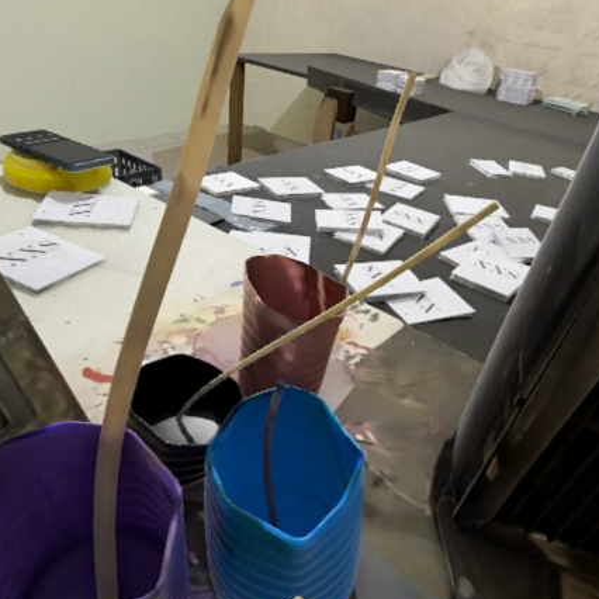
Straight-line distance, the tan stirring stick near x=383, y=163 to the spot at x=338, y=232?
[1] 48.4 cm
[2] 27.0 cm
-> [1]
I'm trying to tell which is farther from the camera, the white printed card near x=18, y=255 or the tan stirring stick near x=383, y=163.
[1] the white printed card
[2] the tan stirring stick
-> [1]
Less than 63 cm from the camera: is that where the spot at x=332, y=501 is?
[1] Yes
[2] No
-> [1]
